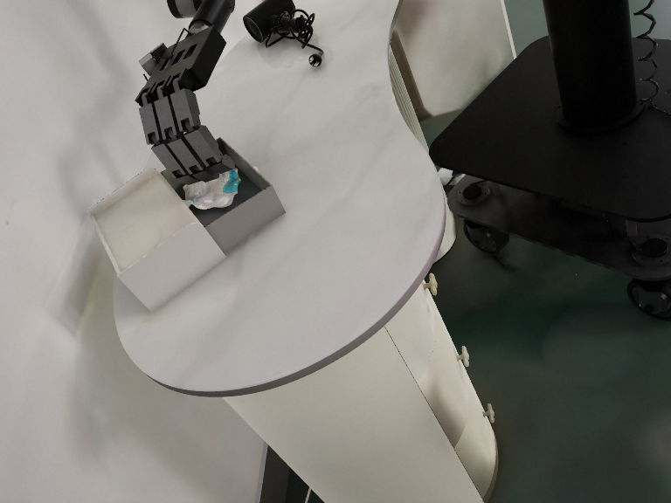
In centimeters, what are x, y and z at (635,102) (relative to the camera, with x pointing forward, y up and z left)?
(135.8, 32.7, -65.9)

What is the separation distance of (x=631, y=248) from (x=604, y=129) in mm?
265

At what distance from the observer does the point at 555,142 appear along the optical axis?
4.599 ft

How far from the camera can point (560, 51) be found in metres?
1.28

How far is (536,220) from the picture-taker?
150.1 centimetres

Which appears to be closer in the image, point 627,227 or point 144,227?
point 144,227

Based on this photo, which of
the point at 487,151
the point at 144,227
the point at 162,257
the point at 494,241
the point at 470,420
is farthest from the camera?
the point at 494,241

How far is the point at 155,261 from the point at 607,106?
100.0 centimetres

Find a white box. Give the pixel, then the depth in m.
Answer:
(192,238), 0.912 m

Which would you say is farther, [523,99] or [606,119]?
[523,99]

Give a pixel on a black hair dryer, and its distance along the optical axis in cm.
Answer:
[282,16], 140.5 cm

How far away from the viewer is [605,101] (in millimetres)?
1317

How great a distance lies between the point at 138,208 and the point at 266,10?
2.210 ft

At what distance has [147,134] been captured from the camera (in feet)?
2.99

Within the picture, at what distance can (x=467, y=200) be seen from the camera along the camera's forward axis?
1.63m

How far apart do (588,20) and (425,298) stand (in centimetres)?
65.0

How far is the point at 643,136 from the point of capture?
4.285ft

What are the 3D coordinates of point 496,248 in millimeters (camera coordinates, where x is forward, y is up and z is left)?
(1718, 9, -448)

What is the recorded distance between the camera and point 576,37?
1229mm
